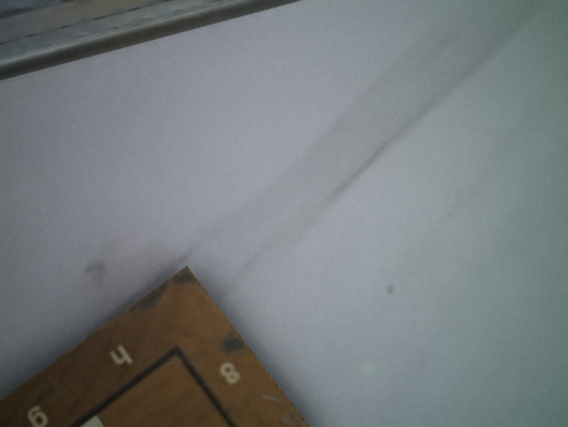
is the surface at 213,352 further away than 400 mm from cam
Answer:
No
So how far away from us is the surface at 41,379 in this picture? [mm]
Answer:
Approximately 160 mm
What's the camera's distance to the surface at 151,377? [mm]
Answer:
Approximately 162 mm
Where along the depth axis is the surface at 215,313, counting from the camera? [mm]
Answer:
Approximately 169 mm
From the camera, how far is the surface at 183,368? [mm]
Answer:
Approximately 163 mm
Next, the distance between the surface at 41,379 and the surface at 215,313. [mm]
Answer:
Approximately 49 mm
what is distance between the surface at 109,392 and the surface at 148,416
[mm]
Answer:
Approximately 12 mm
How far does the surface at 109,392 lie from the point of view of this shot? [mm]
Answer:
Approximately 160 mm
